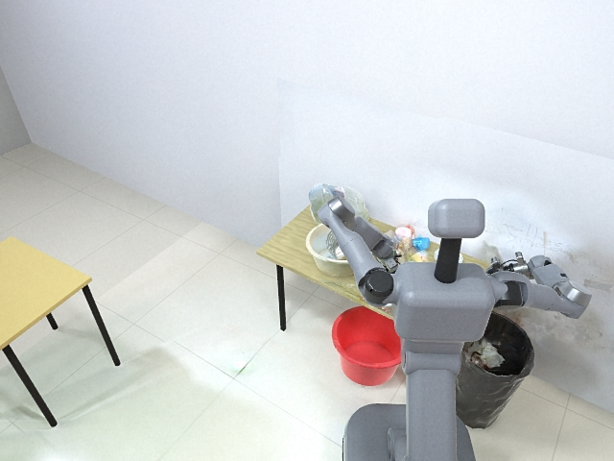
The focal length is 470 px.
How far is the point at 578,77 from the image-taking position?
1792 mm

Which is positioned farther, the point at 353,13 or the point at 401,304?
the point at 353,13

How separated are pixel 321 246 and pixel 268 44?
3.641ft

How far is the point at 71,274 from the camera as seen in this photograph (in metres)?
2.33

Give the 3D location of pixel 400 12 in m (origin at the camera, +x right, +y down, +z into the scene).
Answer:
(0.402, -0.935, 2.043)

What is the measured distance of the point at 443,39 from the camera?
2000 mm

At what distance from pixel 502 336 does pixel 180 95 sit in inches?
96.67

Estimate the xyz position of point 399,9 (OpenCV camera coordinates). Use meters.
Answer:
(0.397, -0.949, 2.037)

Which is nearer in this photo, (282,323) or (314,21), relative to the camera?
(314,21)

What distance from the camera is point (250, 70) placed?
2693 millimetres

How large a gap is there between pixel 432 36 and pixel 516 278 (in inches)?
42.99

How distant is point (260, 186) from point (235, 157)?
253 millimetres

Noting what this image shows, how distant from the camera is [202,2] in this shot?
8.625 feet

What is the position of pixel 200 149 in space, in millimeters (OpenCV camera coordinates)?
(-753, -571, 3343)

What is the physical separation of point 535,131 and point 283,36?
1.31 meters

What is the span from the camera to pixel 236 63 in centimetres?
272.8

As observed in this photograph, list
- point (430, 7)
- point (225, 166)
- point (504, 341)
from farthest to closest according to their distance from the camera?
point (225, 166) > point (504, 341) > point (430, 7)

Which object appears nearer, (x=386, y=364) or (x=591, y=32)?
(x=591, y=32)

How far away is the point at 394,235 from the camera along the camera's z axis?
248.3 centimetres

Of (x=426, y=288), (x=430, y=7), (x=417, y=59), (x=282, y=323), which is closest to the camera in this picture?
(x=426, y=288)

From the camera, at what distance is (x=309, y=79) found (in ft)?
8.19

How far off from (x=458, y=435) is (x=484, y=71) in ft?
5.22

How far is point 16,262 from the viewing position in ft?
7.88
